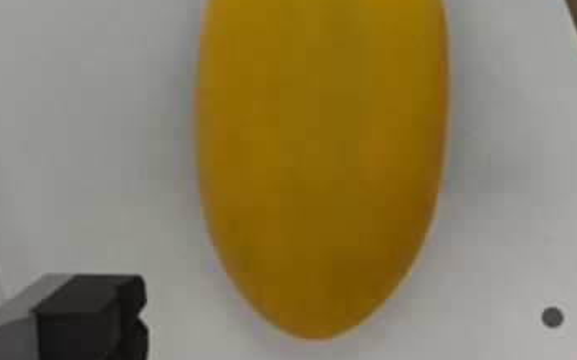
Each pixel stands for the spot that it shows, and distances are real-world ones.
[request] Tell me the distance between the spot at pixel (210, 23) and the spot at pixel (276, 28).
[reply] 1.8 centimeters.
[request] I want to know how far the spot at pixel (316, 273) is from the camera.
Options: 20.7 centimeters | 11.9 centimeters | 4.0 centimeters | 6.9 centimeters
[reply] 11.9 centimeters
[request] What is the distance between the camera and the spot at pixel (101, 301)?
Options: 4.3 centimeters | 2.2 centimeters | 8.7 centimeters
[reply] 8.7 centimeters
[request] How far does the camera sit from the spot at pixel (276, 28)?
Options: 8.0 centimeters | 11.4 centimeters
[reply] 11.4 centimeters
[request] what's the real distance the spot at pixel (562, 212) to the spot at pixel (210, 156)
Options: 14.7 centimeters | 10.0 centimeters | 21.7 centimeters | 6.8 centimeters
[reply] 10.0 centimeters
